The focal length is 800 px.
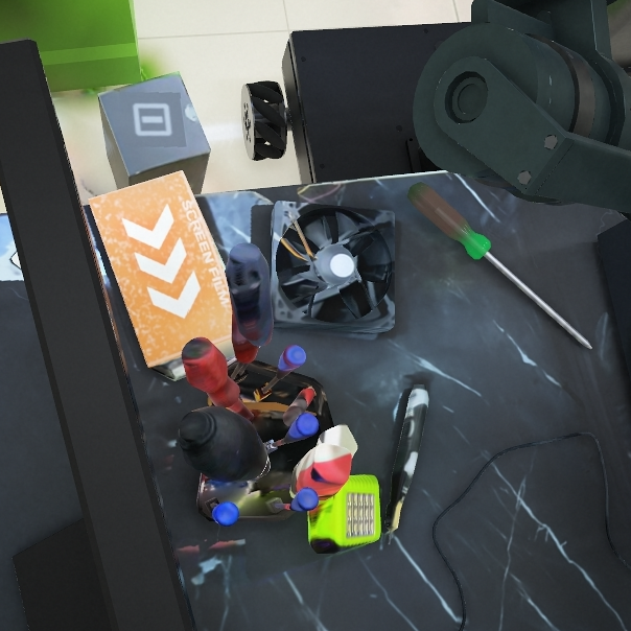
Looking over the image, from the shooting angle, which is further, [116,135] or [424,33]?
[424,33]

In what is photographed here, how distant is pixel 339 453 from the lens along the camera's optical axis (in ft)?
2.053

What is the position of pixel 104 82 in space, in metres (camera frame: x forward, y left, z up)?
(1.707, 0.449, 0.497)

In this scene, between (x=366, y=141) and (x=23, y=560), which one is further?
(x=366, y=141)

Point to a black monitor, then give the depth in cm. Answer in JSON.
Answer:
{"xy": [126, 537], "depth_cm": 32.2}

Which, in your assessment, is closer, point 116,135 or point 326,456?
point 326,456

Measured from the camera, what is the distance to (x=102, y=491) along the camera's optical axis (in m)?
0.324

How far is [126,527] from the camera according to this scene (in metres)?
0.322

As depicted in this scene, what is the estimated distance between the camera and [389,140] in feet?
5.029

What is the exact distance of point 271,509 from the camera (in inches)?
28.92

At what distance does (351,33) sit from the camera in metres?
1.564

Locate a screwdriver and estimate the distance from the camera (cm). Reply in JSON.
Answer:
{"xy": [420, 195], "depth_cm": 83.7}

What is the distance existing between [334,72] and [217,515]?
1137mm

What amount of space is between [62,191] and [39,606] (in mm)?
489

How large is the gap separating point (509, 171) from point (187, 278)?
1.718ft

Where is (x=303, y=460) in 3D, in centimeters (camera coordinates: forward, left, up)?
(65.5, 1.0, -11.8)

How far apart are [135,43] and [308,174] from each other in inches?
17.39

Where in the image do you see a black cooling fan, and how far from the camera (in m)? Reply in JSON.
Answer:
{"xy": [342, 275], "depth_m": 0.801}

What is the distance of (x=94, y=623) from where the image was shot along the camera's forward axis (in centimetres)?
70.7

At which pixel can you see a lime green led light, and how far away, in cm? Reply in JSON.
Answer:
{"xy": [333, 531], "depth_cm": 66.4}

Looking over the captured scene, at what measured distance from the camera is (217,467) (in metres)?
0.584
